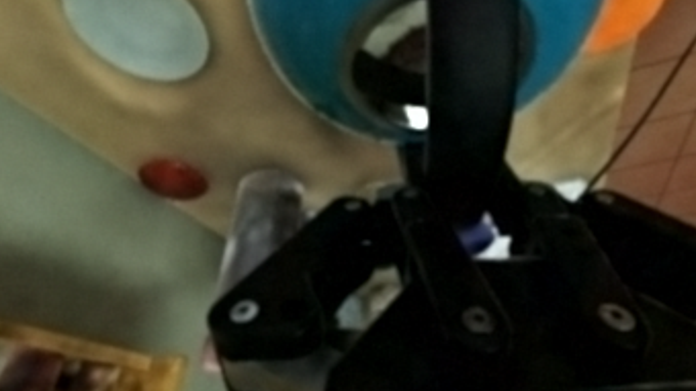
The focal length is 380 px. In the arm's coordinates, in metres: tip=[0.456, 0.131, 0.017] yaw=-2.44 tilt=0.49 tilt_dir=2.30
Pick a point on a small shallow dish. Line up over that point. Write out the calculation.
Small shallow dish: pixel (158, 23)
Where the gripper would land: (428, 66)
Gap right in the picture ~ -0.192 m
Gap up in the picture ~ -0.030 m (measured in the arm's xy plane; from this camera angle, the point appears above the landing spot)
Picture right, in the arm's axes = (cos(yaw), sin(yaw)) = (cos(-2.44), sin(-2.44)) = (-0.764, -0.645)
Picture up, in the arm's axes = (-sin(yaw), cos(yaw)) = (0.645, -0.764)
Move = gap right * picture right + gap up * picture up = -0.192 * (-0.764, -0.645) + (-0.030) * (0.645, -0.764) = (0.127, 0.147) m
Goal = tip + move = (0.456, 0.131) + (0.127, 0.147) = (0.583, 0.278) m
Distance to move = sqrt(0.127**2 + 0.147**2) = 0.194 m
Lined up already (within 0.02 m)? 0.194 >= 0.02, so no
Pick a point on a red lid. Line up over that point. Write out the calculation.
Red lid: pixel (179, 185)
Where the gripper would land: (428, 66)
Gap right in the picture ~ -0.260 m
Gap up in the picture ~ -0.228 m
Picture right, in the arm's axes = (cos(yaw), sin(yaw)) = (cos(-2.44), sin(-2.44)) = (-0.764, -0.645)
Picture up, in the arm's axes = (-sin(yaw), cos(yaw)) = (0.645, -0.764)
Move = gap right * picture right + gap up * picture up = -0.260 * (-0.764, -0.645) + (-0.228) * (0.645, -0.764) = (0.052, 0.342) m
Goal = tip + move = (0.456, 0.131) + (0.052, 0.342) = (0.508, 0.473) m
Distance to move = sqrt(0.052**2 + 0.342**2) = 0.346 m
Lined up already (within 0.02 m)? 0.346 >= 0.02, so no
